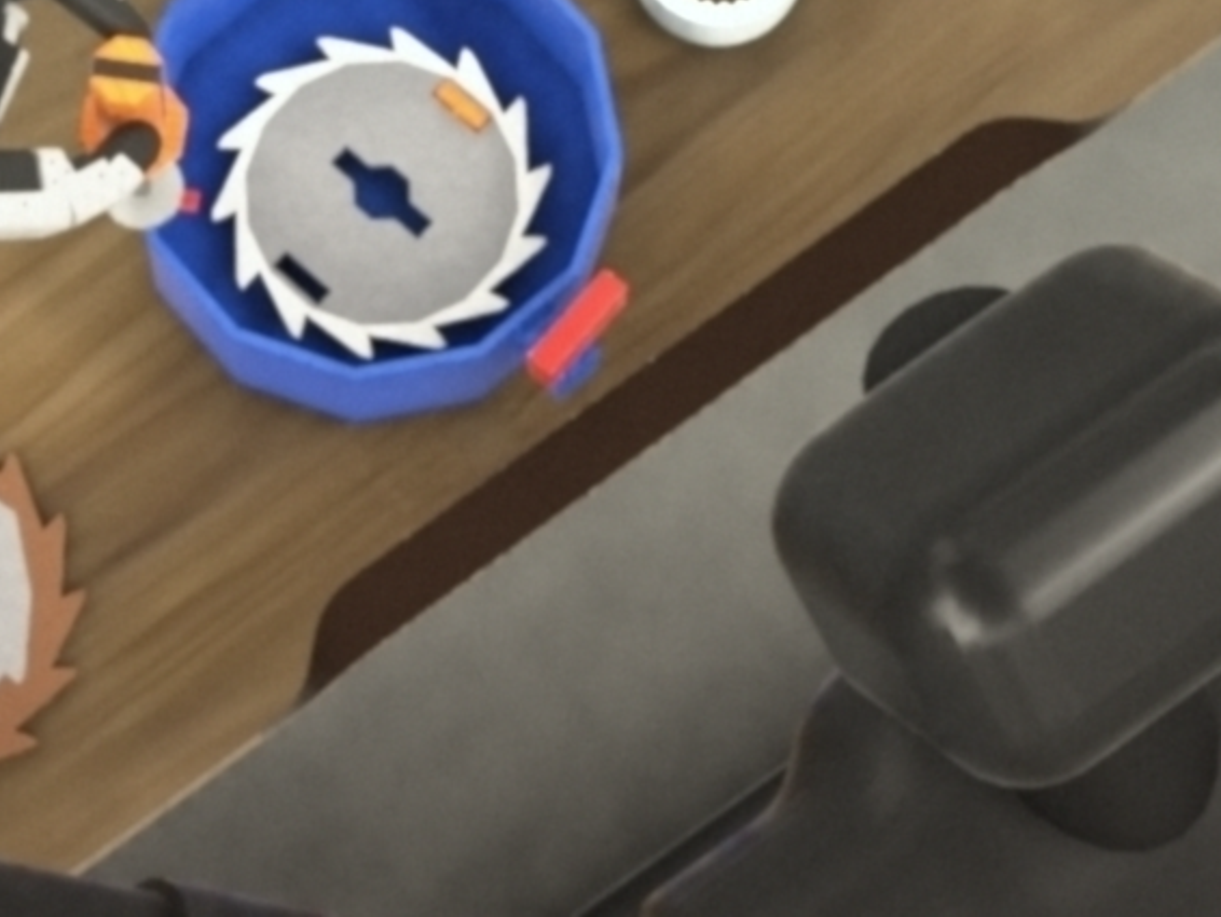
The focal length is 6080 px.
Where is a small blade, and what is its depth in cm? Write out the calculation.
Location: (341, 244)
Endpoints: (213, 218), (550, 170)
Span in pixels = √((550 - 213)² + (218 - 170)²) = 340 px
Physical span ≈ 13.1 cm
Depth = focal length · physical span / span in pixels = 6080 · 13.1 / 340 = 234.3 cm
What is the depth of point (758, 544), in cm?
311.7
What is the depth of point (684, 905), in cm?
190.5
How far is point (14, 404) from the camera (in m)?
2.355
